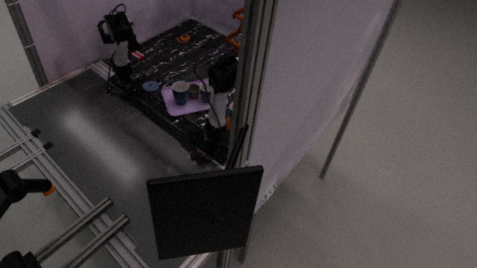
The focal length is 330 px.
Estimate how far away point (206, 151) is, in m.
1.428
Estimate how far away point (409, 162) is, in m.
2.365
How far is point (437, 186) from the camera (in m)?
2.221
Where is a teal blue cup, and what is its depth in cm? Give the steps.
Location: (180, 89)
Endpoints: (180, 81), (180, 105)
Size in pixels = 105 - 81 = 24 px
Real size ≈ 12.3 cm
Depth = focal length · real size / size in pixels = 330 · 12.3 / 24 = 169.1 cm
